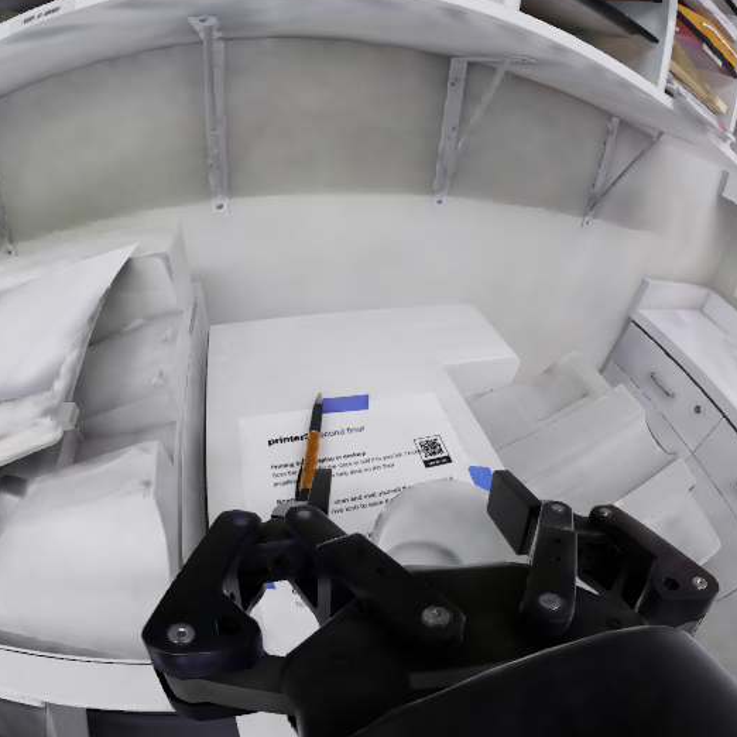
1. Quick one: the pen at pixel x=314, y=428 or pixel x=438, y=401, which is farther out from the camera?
Pixel x=438, y=401.
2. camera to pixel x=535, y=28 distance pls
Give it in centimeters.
22.7 cm.
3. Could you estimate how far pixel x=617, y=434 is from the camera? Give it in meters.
0.407 m.
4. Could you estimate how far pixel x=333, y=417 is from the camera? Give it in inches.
14.7 in.
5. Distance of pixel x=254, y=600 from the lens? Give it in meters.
0.095 m.
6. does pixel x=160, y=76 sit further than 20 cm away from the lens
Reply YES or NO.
YES.
